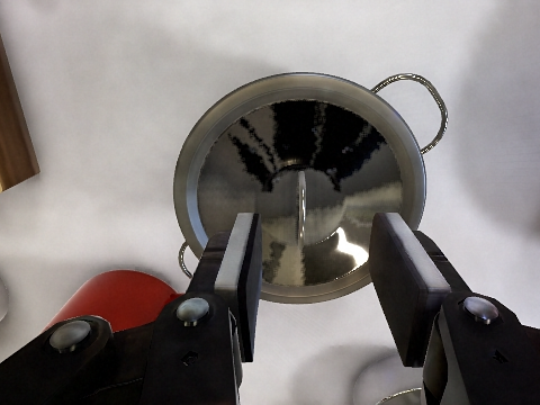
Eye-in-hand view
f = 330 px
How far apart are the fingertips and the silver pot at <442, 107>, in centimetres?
approx. 7.3 centimetres
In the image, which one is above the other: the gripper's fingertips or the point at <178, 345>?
the gripper's fingertips
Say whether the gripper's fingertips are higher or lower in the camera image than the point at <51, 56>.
lower
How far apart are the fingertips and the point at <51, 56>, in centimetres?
approx. 17.2 centimetres
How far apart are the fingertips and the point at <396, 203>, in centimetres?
approx. 4.9 centimetres
